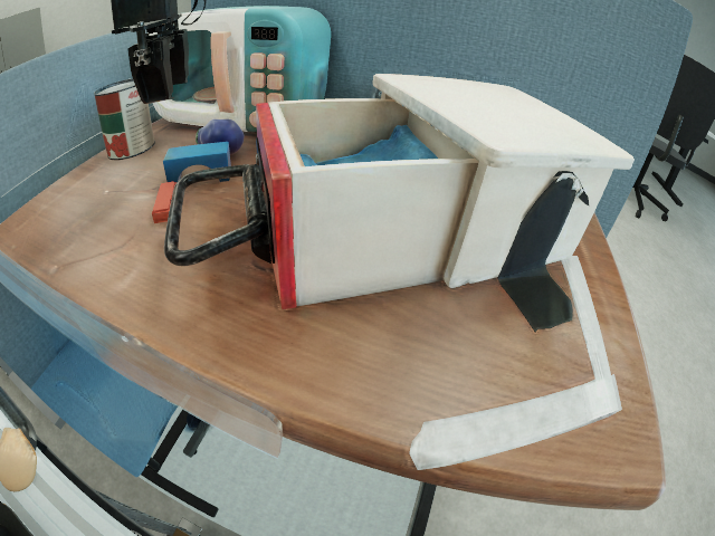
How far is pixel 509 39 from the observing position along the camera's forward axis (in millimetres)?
330

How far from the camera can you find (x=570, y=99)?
13.71 inches

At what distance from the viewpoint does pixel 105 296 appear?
0.193 meters

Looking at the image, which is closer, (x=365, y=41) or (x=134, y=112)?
(x=134, y=112)

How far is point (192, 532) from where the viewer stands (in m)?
0.511

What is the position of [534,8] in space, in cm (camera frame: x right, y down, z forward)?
(20.2, -29.6, 29.5)

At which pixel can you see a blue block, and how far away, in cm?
[188,158], 27.8 cm

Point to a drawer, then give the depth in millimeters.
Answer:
[366,209], 173 millimeters

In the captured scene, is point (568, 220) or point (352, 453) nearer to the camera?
point (352, 453)

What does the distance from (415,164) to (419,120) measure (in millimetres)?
102

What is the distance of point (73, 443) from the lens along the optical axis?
2.088ft

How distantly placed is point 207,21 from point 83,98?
0.695 feet

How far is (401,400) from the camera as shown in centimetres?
16.6

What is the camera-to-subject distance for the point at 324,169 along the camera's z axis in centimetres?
15.2

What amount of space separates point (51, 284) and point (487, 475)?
301mm

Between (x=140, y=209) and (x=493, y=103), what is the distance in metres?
0.295

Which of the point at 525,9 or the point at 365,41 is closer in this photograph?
the point at 525,9

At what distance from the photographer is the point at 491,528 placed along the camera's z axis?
62.1 cm

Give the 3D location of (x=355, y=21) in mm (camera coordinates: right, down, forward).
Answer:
(-2, -307, 371)

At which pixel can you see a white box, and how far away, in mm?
(522, 191), 188 mm
